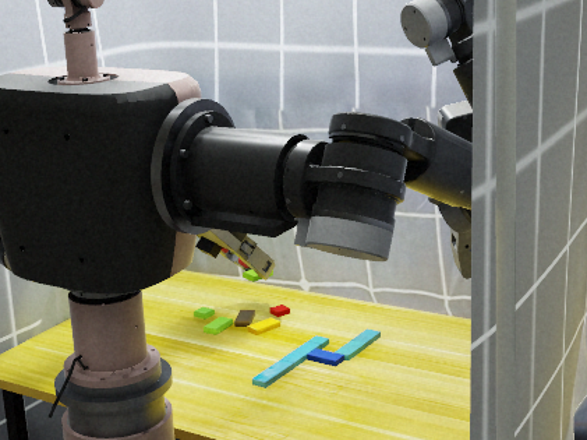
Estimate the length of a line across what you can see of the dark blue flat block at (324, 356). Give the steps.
True size ≈ 6.4 cm
Edges: (308, 353), (343, 361)
Size in pixels = √((343 - 308)² + (361 - 353)²) = 36 px
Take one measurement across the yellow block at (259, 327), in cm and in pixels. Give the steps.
True size ≈ 6.5 cm
Edges: (248, 331), (279, 321)
Size in pixels = √((279 - 248)² + (331 - 321)²) = 33 px
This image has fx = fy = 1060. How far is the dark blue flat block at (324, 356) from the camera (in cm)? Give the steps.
Distance = focal length × true size / size in pixels = 1060 × 6.4 / 36 = 188.4 cm
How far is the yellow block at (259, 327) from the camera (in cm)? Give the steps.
Distance = focal length × true size / size in pixels = 1060 × 6.5 / 33 = 208.8 cm
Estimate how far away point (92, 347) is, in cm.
142.0
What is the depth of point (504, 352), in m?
1.01
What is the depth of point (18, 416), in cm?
191.9
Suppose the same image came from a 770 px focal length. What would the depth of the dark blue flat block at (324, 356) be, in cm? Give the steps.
Distance = focal length × true size / size in pixels = 770 × 6.4 / 36 = 136.9 cm
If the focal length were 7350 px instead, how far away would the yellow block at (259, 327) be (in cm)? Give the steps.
Distance = focal length × true size / size in pixels = 7350 × 6.5 / 33 = 1447.7 cm
